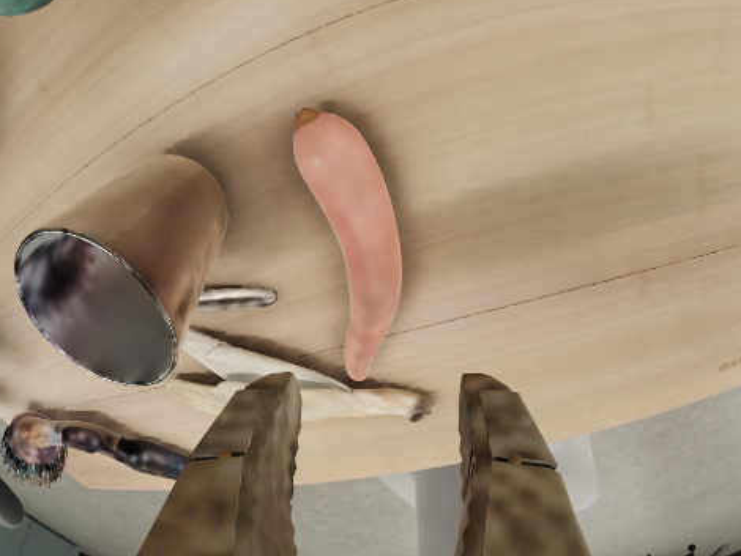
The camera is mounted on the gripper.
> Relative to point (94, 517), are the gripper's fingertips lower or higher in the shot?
higher
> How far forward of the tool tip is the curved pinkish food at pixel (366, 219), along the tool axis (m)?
approx. 0.058 m
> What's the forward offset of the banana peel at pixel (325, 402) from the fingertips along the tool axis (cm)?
approx. 6.3 cm
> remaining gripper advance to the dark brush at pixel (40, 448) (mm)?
approx. 43 mm
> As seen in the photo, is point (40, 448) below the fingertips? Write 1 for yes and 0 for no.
1
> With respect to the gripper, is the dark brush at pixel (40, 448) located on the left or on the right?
left
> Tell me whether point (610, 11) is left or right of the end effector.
right
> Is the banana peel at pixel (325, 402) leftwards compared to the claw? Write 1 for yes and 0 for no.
1
